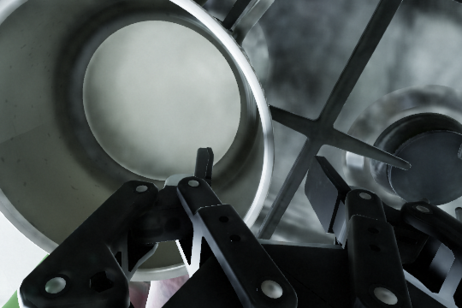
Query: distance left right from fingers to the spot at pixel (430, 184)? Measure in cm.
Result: 17.1 cm to the right
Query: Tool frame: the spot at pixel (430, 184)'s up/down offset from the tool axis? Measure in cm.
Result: 6.4 cm down
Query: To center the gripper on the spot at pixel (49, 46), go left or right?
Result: left
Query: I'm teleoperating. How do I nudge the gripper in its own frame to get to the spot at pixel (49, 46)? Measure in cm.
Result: 13.3 cm to the left, then 5.4 cm up, then 7.2 cm forward
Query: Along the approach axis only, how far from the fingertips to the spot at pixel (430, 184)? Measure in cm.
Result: around 10.2 cm
